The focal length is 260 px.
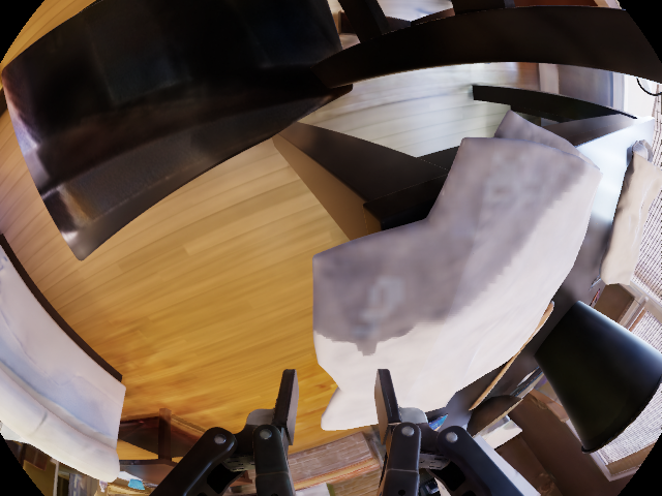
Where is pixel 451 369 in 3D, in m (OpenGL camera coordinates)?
(0.107, -0.108, -0.197)

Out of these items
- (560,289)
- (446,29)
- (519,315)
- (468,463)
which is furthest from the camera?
(560,289)

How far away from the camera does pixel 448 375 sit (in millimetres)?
201

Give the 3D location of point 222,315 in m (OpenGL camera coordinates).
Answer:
(-0.467, -0.293, -1.037)

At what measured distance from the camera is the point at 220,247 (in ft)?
2.907

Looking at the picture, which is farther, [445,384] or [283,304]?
[283,304]

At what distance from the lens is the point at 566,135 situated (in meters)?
0.214

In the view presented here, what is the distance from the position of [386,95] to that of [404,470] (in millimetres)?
961

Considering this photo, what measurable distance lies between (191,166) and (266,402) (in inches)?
64.87

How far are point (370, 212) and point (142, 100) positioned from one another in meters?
0.370

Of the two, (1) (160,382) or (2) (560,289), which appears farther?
(1) (160,382)

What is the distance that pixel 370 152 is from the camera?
0.239m

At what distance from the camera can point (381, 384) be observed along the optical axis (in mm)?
115

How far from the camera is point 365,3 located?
0.592ft

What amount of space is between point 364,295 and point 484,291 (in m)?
0.087

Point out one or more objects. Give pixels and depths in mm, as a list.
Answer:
- black bin [584,375]: 279 mm
- black chair [119,132]: 267 mm
- folded white towel [625,228]: 241 mm

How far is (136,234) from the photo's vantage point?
0.747 metres

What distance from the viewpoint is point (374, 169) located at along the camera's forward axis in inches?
7.77
